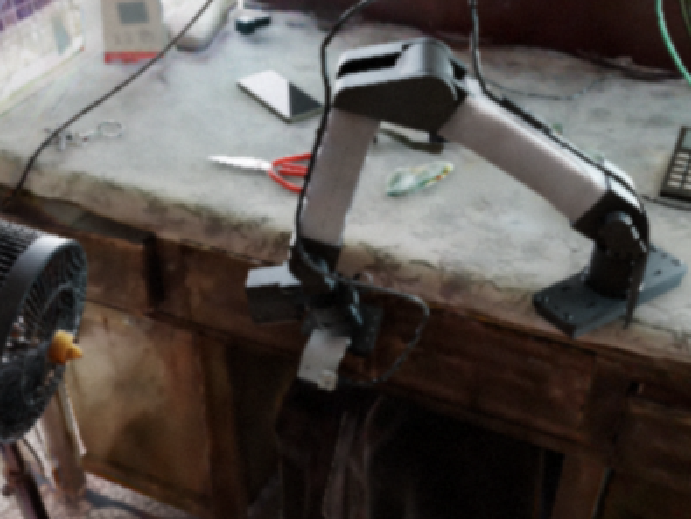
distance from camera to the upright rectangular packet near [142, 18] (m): 1.71
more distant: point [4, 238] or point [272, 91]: point [272, 91]
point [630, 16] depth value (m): 1.66
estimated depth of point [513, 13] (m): 1.74
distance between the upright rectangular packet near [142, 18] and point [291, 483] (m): 0.90
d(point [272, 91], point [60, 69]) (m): 0.48
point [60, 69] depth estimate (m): 1.82
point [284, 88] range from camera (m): 1.62
